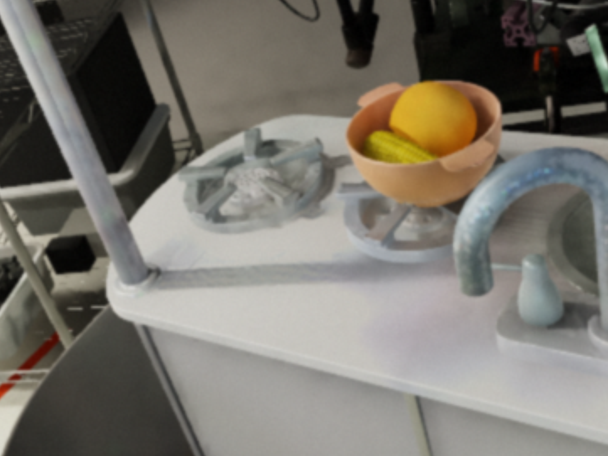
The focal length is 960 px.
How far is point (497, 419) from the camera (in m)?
0.620
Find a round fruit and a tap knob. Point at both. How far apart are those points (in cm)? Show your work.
Round fruit: at (447, 118), depth: about 72.3 cm
Tap knob: at (543, 293), depth: about 60.5 cm
Difference across the image: about 13.4 cm
Depth difference = 72.3 - 60.5 = 11.8 cm
Total distance = sqrt(difference across the image^2 + depth difference^2) = sqrt(13.4^2 + 11.8^2) = 17.9 cm
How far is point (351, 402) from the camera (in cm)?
70.1
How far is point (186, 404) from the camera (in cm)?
84.5
